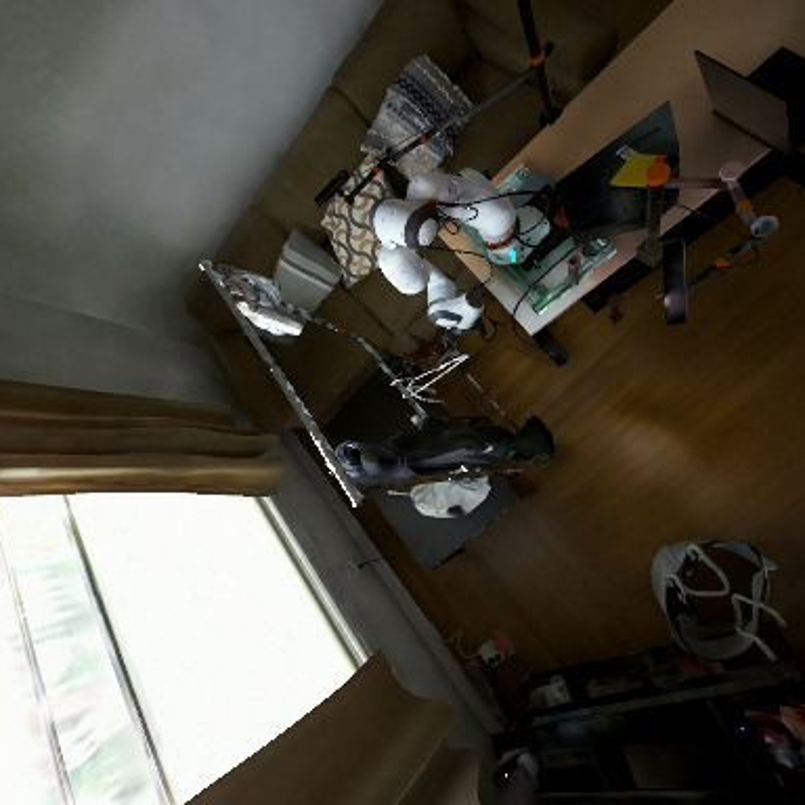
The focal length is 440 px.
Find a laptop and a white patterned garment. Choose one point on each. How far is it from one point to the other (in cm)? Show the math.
Laptop: at (757, 99), depth ≈ 108.6 cm
White patterned garment: at (248, 305), depth ≈ 121.3 cm
Offset in the image plane ≈ 137.5 cm
Depth offset = 121.3 - 108.6 = 12.7 cm
Total distance = √(offset in the image plane² + depth offset²) = √(137.5² + 12.7²) = 138.1 cm
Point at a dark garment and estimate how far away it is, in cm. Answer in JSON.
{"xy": [487, 445], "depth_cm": 95.0}
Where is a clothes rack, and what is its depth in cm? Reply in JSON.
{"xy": [361, 485], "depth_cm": 90.6}
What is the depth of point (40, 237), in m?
2.10
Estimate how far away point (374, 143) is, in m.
2.11
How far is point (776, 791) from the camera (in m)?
1.20
